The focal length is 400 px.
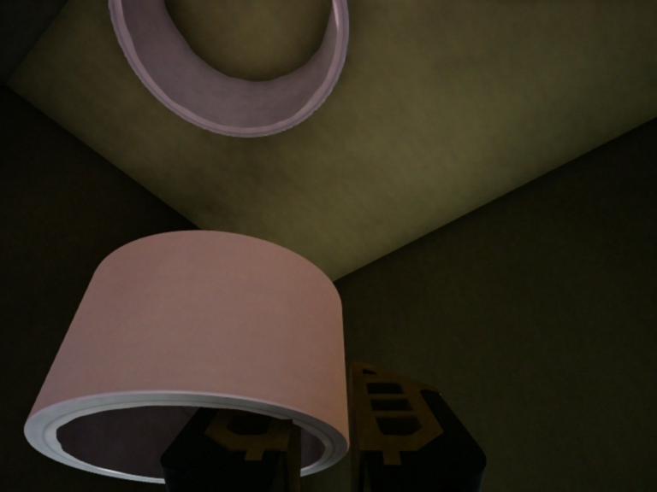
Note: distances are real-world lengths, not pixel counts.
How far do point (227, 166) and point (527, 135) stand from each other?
0.581ft

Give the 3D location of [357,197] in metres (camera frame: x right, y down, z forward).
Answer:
(0.019, -0.031, 0.262)

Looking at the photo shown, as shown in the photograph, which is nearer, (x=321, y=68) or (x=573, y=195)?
(x=321, y=68)

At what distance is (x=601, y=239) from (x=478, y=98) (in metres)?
0.099

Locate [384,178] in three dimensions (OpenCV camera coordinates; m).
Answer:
(0.035, -0.042, 0.252)

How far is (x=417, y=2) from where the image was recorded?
0.184m

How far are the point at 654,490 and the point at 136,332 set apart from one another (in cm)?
19.3

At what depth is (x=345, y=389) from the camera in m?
0.125

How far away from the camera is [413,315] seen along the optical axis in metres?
0.258

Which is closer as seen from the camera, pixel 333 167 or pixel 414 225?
pixel 333 167

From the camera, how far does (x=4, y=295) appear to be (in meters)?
0.162

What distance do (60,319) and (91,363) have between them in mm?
102

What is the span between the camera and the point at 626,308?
18.9cm

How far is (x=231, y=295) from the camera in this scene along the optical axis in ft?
0.348

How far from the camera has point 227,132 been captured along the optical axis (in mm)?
174

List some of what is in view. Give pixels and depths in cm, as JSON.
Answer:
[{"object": "thin pink tape roll", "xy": [191, 84], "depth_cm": 18.0}]

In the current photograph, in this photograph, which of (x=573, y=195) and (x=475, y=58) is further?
(x=573, y=195)

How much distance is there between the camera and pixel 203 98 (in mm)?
179
